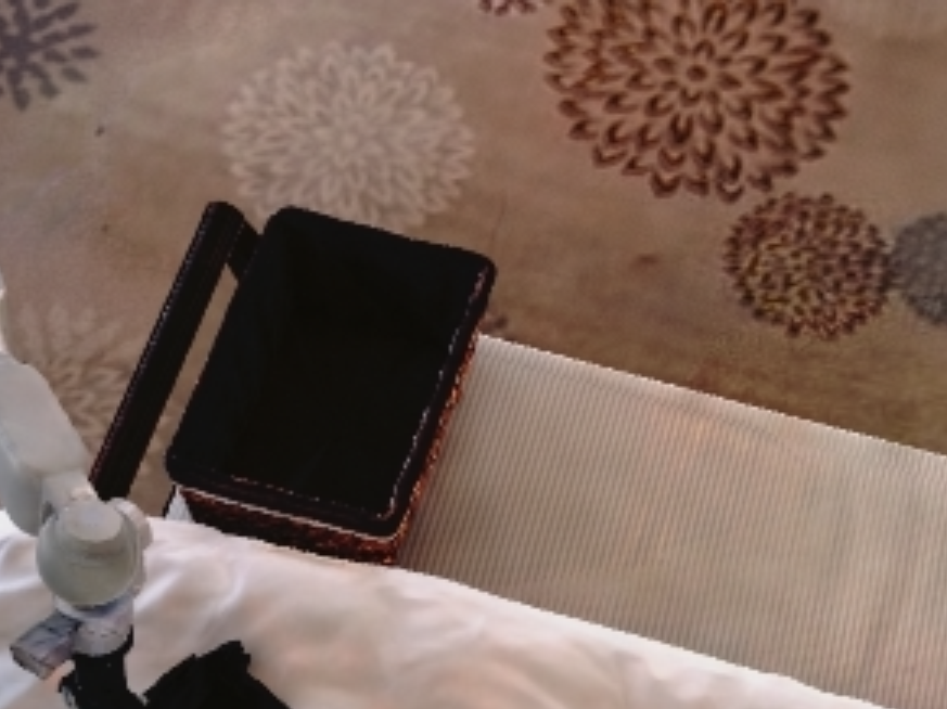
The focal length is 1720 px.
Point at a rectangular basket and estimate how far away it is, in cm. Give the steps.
Location: (323, 343)
Edge pixels: (215, 340), (445, 429)
Span in pixels = sqrt((445 - 215)**2 + (429 - 340)**2) = 247 px
True span ~ 31.6 cm
Distance = focal length * true span / span in pixels = 1720 * 31.6 / 247 = 220.0 cm
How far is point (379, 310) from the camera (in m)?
2.400
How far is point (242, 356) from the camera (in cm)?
225.3
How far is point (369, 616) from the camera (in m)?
2.061
